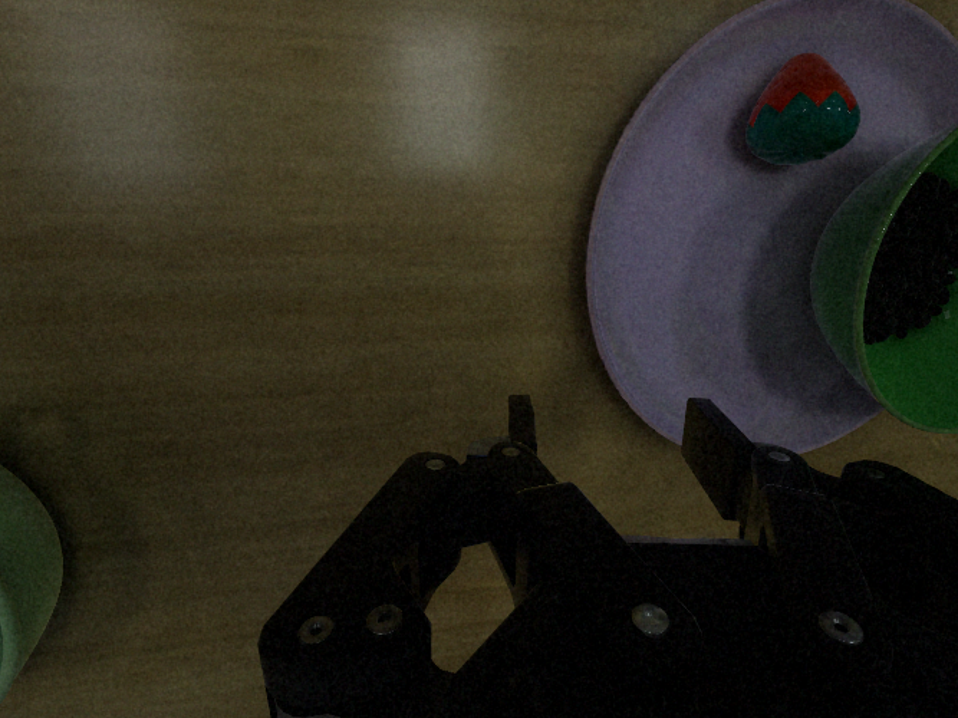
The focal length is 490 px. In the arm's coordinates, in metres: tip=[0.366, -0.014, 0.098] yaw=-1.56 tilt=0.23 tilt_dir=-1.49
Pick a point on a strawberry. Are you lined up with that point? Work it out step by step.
Strawberry: pixel (806, 102)
Going straight down, the gripper lands at: (526, 337)
Gap right in the picture ~ 0.112 m
Gap up in the picture ~ 0.115 m
Picture right, in the arm's axes = (cos(yaw), sin(yaw)) = (cos(-1.56), sin(-1.56)) = (0.011, -1.000)
Picture up, in the arm's axes = (-sin(yaw), cos(yaw)) = (1.000, 0.011)
Move = gap right * picture right + gap up * picture up = 0.112 * (0.011, -1.000) + 0.115 * (1.000, 0.011) = (0.116, -0.111) m
Target = tip + move = (0.366, -0.014) + (0.116, -0.111) = (0.482, -0.125) m
Length of the move = sqrt(0.116**2 + (-0.111)**2) = 0.161 m
Lined up (within 0.02 m)? 0.161 >= 0.02, so no
